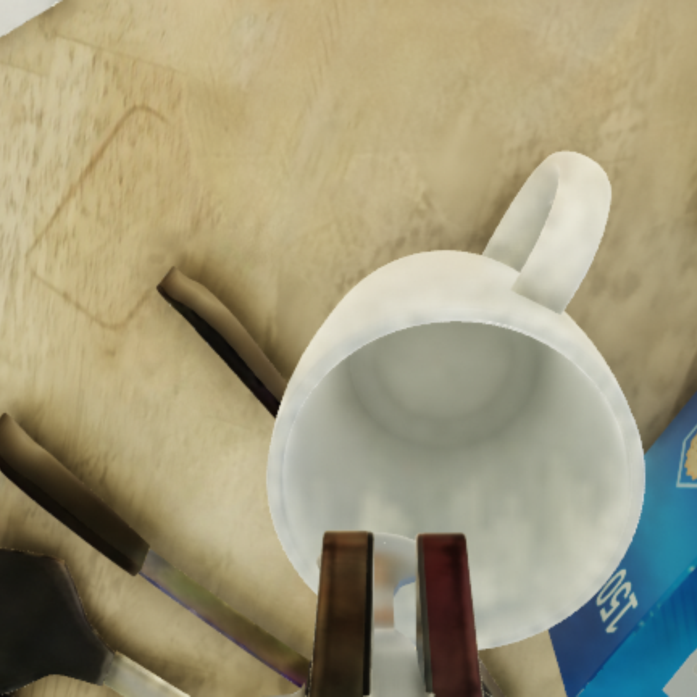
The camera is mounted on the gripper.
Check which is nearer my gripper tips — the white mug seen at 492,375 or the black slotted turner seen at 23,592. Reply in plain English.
Looks like the white mug.
